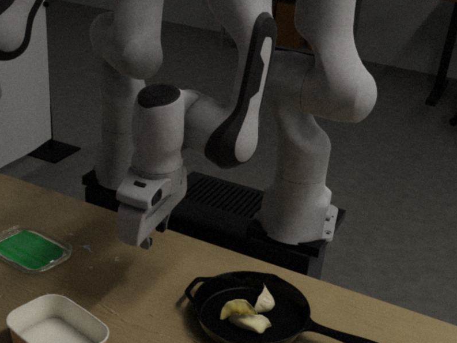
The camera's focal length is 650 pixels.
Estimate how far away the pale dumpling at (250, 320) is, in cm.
115.4
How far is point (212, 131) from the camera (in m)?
1.07
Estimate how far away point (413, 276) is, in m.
2.71
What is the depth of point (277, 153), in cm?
137.1
